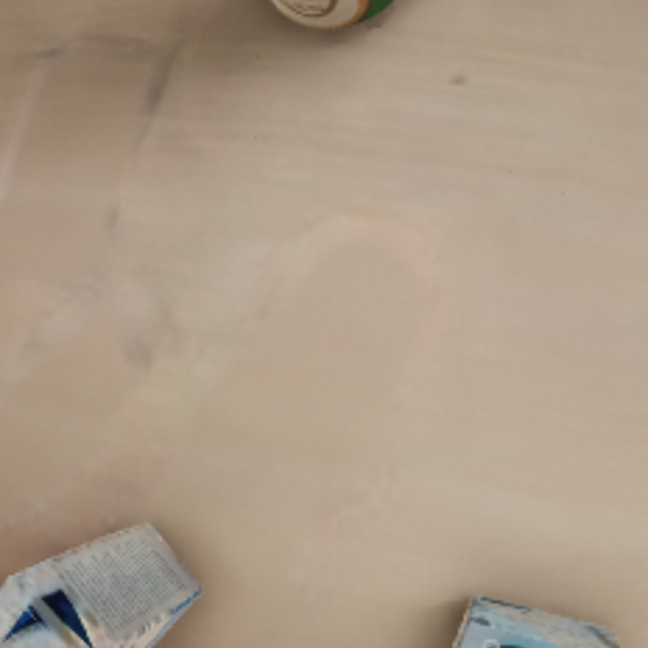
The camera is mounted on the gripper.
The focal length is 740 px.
> Find the depth of the point at (79, 532). Answer in metres. A rough figure will do. Answer in JSON.
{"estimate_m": 0.33}
> How far away from the viewer does the point at (333, 565) sit, in metres? A rough figure will do. Answer in JSON.
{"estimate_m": 0.29}
> Distance of the point at (272, 328) from the lens, in metres? A rough figure will do. Answer in JSON.
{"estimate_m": 0.31}
> So how far is the point at (509, 104) from the point at (585, 467), in metres? A rough figure will do. Answer in JSON.
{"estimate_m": 0.15}
> how far the point at (79, 532) from the point at (272, 328)
Answer in metres. A rough figure will do. Answer in JSON.
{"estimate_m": 0.14}
> Depth reading at the point at (361, 546), in metres? A rough figure will do. Answer in JSON.
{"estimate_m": 0.29}
